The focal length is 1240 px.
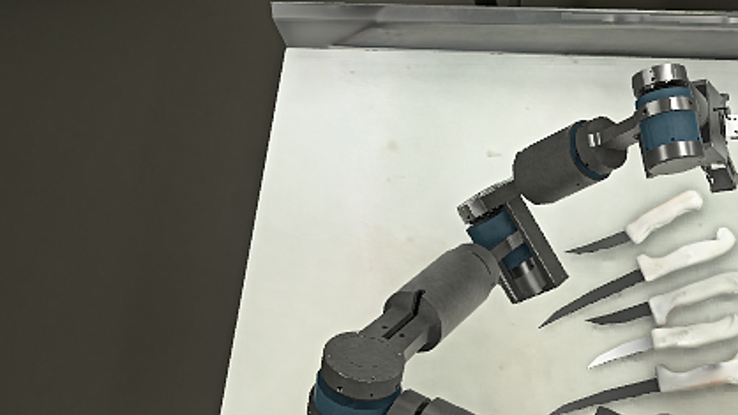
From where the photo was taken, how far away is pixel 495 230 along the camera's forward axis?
4.879 ft

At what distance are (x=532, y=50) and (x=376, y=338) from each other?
2.525 ft

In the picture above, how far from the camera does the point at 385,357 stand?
1260mm

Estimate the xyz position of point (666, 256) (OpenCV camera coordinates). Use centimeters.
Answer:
(41.7, 6.9, 172.3)

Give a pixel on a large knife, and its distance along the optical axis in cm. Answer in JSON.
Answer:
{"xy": [717, 248], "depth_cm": 170.9}

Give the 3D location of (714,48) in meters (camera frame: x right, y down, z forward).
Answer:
(0.512, -0.235, 1.827)

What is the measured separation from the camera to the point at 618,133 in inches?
51.55

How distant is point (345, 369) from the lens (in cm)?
123.1

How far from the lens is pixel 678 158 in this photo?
4.070ft

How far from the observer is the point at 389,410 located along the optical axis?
123.9cm

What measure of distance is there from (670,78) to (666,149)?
76mm

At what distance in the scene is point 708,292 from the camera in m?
1.689

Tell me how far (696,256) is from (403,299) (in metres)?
0.563

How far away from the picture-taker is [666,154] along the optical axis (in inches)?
49.00

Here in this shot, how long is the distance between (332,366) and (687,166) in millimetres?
419
